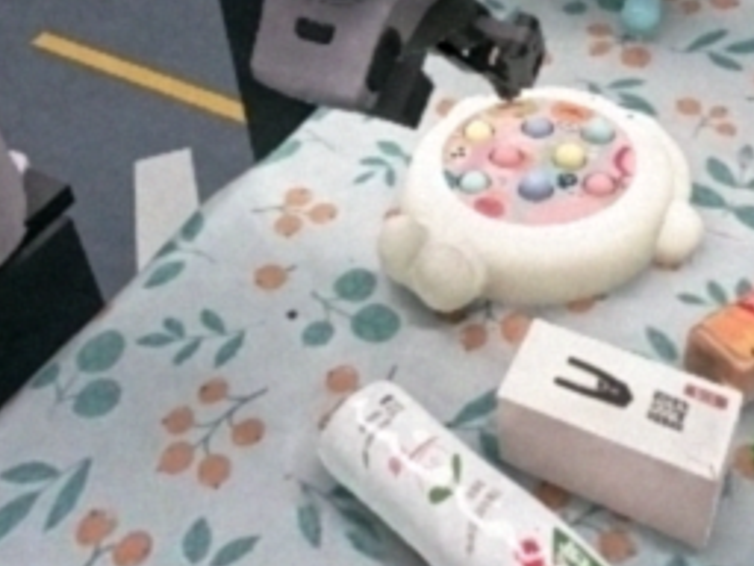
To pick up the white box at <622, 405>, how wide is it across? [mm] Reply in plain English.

Edge to edge, the white box at <622, 405> spans 88 mm.

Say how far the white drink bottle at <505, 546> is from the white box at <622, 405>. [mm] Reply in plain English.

Straight-line distance, the white drink bottle at <505, 546> to the white box at <622, 405>: 109 mm.

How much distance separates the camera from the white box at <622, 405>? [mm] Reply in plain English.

The depth at the white box at <622, 405> is 593 mm.

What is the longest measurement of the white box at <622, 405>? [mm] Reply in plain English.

The longest side of the white box at <622, 405> is approximately 129 mm.

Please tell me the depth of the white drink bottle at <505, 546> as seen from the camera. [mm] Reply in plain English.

The depth at the white drink bottle at <505, 546> is 535 mm.

